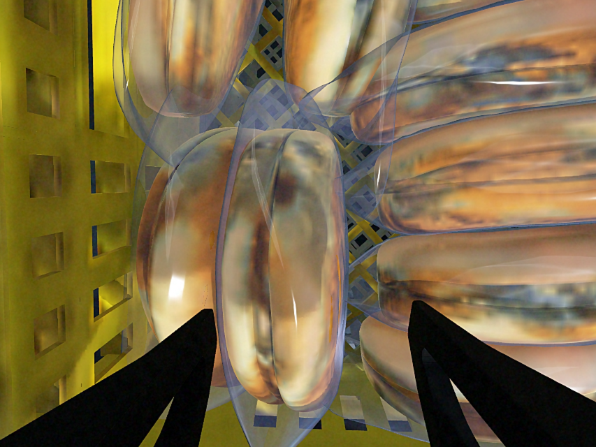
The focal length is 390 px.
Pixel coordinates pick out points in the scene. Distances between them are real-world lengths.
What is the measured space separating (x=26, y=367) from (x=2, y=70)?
0.278 ft

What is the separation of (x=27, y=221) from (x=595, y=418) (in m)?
0.14

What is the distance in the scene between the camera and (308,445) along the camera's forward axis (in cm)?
19.8

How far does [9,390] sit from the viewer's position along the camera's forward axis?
114mm

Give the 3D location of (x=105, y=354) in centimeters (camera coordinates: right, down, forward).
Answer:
(-9.4, 6.4, 19.4)

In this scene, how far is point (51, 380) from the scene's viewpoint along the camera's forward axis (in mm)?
131

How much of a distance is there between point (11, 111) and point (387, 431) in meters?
0.21

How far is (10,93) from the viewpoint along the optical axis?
109 millimetres

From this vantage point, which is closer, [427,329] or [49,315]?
[427,329]

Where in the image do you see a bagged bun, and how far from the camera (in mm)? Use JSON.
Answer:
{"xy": [277, 364], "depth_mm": 158}

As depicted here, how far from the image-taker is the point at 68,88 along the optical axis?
0.13m

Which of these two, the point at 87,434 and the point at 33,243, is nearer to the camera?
the point at 87,434

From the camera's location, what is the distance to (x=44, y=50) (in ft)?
0.40

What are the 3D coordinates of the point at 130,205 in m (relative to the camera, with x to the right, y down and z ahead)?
(-0.076, -0.008, 0.181)

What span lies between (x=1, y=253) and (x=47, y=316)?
0.139 ft

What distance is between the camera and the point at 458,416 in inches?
3.96

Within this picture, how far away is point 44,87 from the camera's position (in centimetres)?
13.4

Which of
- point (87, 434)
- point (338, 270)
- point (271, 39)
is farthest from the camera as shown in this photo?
point (271, 39)
